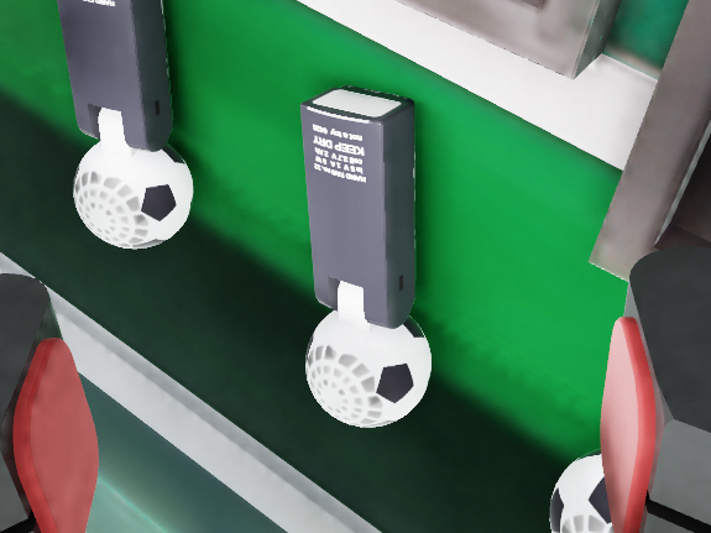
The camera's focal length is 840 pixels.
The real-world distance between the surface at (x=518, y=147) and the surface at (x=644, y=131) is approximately 8.0 centimeters.
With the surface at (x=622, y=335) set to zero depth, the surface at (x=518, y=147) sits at 20.9 centimeters.
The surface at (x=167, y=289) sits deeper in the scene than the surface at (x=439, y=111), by 22.3 centimeters.
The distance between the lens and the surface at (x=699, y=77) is 25.3 centimeters.
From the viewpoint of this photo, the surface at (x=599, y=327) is 37.5 centimeters away.
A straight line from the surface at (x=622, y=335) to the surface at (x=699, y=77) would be 14.5 centimeters long.
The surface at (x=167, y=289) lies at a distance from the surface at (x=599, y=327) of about 32.0 centimeters.
